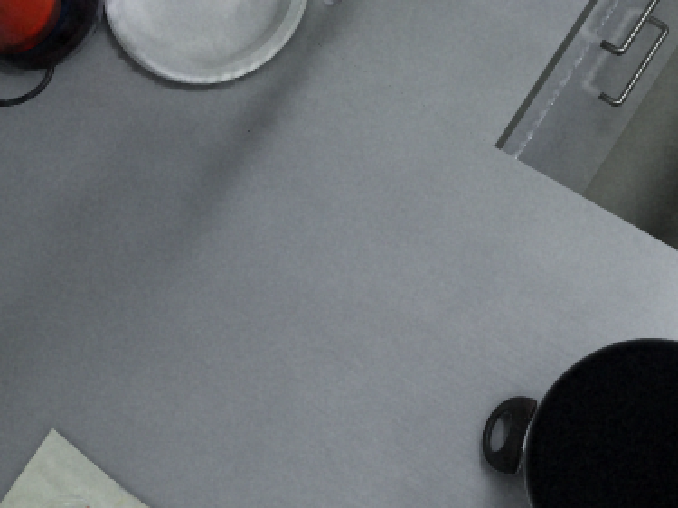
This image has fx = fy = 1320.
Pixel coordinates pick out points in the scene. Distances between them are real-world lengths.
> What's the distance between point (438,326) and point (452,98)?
26 centimeters.
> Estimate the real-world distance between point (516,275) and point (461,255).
6 centimeters.
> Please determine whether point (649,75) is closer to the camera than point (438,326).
Nope.
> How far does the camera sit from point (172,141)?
151 centimeters.
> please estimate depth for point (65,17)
153 centimeters.
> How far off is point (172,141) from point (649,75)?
100 centimeters.
